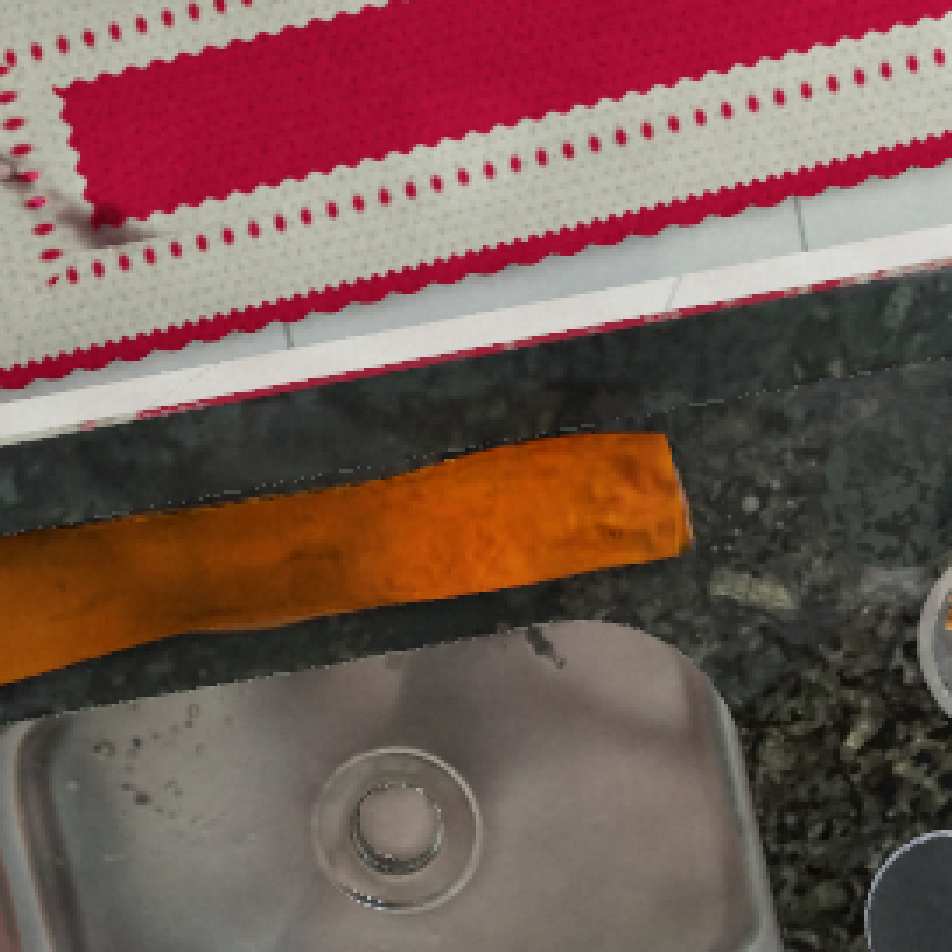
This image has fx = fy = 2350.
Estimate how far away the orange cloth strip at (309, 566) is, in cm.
126.2
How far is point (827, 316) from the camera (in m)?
1.224
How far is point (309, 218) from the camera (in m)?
2.170
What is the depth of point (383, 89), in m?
2.156
